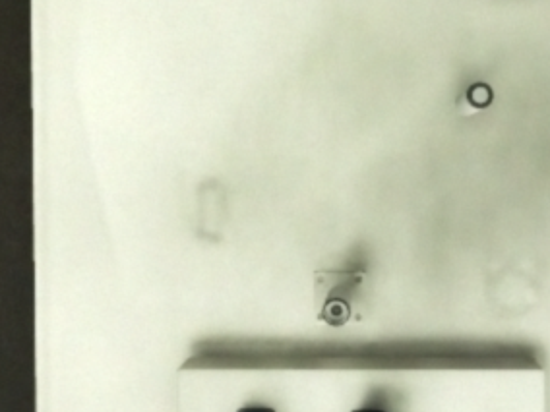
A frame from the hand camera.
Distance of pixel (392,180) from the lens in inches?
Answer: 5.8 inches.
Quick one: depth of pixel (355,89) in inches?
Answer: 5.7 inches.
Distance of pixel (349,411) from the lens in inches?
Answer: 5.8 inches.
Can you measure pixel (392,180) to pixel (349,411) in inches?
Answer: 2.9 inches.
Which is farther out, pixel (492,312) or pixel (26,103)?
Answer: Pixel (26,103).
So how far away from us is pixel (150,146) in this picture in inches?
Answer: 6.4 inches.
